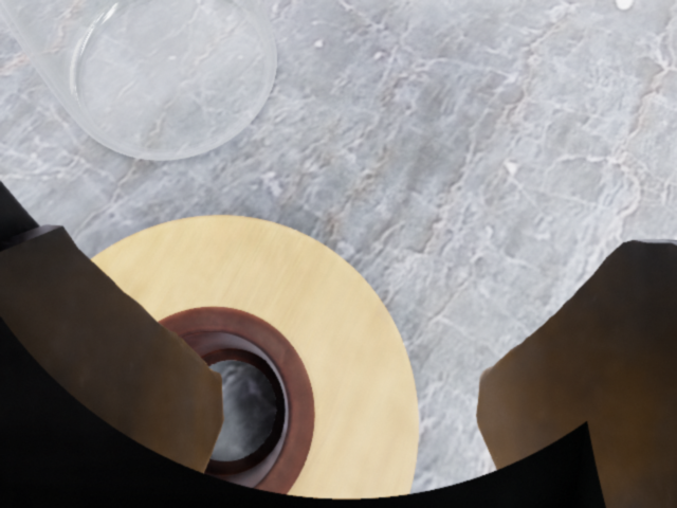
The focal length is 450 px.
With a tolerance of 30 mm, is the gripper pointed at the spot at (394,481)?
no
What's the left-right, up-down, front-back correction to get the jaws on the spot at (655,130)?
126 mm to the right, 54 mm up, 97 mm forward
Sideways, where's the spot at (457,413) compared to the fingertips?
38 mm to the right
What's the approach distance from the fingertips to the spot at (457,413)?
44 mm
